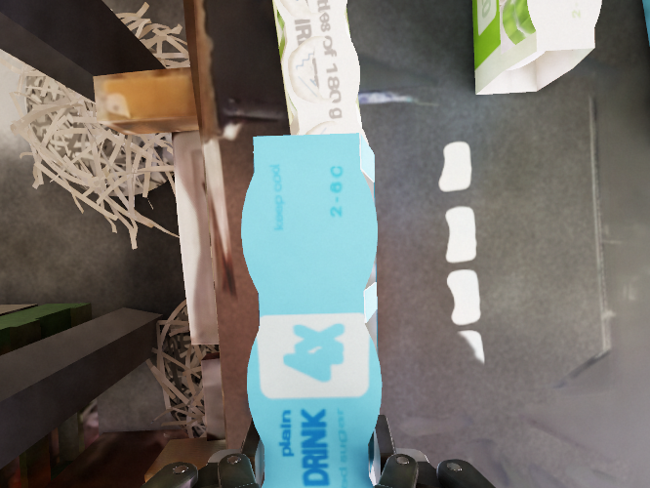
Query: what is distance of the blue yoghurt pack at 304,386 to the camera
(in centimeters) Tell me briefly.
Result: 16.8 centimetres from the camera.
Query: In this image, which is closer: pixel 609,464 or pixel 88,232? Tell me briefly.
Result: Pixel 609,464, I think.
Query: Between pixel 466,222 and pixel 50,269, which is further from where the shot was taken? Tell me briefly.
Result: Pixel 50,269 sits farther back.
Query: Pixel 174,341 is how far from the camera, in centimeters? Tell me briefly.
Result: Close to 112.4 centimetres.
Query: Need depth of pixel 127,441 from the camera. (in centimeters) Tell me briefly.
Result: I'd estimate 113.9 centimetres.
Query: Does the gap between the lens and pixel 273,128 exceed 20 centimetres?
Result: Yes.
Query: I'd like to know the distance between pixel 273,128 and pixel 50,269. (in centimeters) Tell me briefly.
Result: Best guess: 108.9 centimetres.
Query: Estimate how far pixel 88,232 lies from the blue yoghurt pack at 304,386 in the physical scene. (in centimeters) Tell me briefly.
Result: I'd say 121.7 centimetres.
